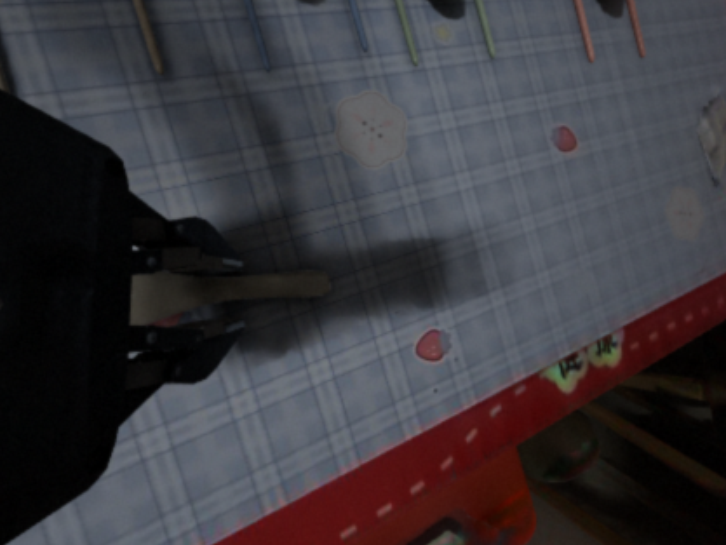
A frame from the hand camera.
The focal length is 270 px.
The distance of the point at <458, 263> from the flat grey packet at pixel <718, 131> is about 368mm.
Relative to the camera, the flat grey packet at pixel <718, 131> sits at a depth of 311mm.
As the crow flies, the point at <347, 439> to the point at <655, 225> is 367mm.
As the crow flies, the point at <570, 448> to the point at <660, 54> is 872mm.
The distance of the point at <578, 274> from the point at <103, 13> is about 409mm.
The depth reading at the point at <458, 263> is 222mm.
